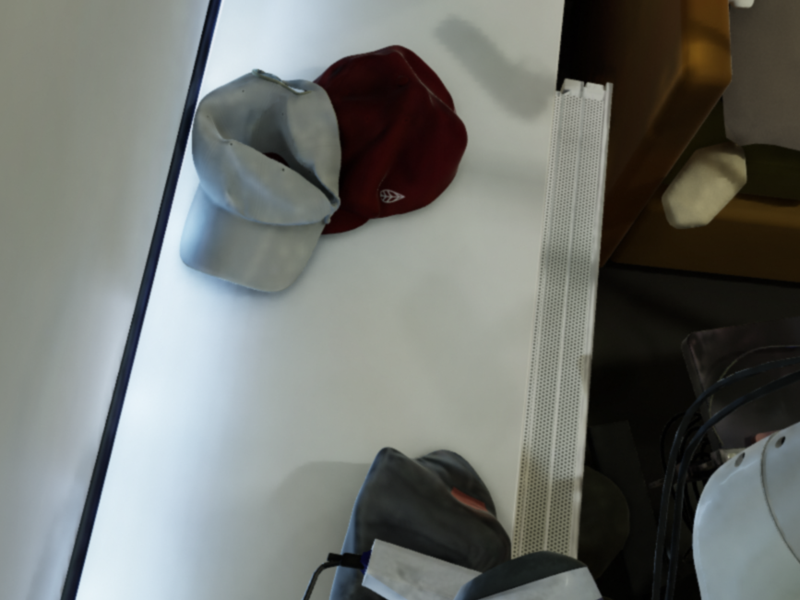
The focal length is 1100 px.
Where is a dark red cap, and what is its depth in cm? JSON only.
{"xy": [393, 125], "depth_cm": 121.1}
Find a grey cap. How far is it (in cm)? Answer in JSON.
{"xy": [250, 197], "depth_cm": 121.0}
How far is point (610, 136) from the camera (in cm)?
192.0
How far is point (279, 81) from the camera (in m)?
1.254
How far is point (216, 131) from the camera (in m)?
1.233
